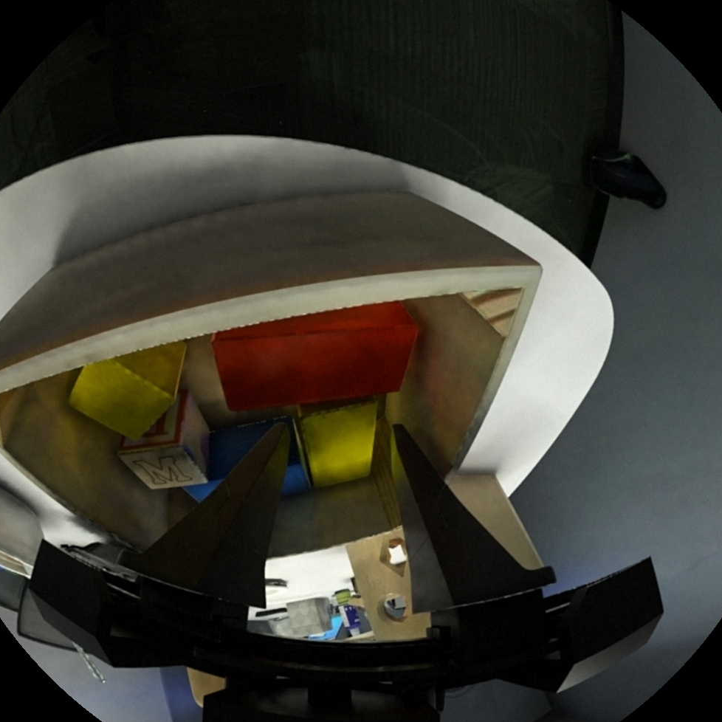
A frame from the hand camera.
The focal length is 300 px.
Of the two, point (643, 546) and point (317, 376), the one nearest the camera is point (317, 376).
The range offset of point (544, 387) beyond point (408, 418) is 9 cm.
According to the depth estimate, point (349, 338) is 8 cm from the camera.
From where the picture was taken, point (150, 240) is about 6 cm away.
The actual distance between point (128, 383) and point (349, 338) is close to 7 cm.
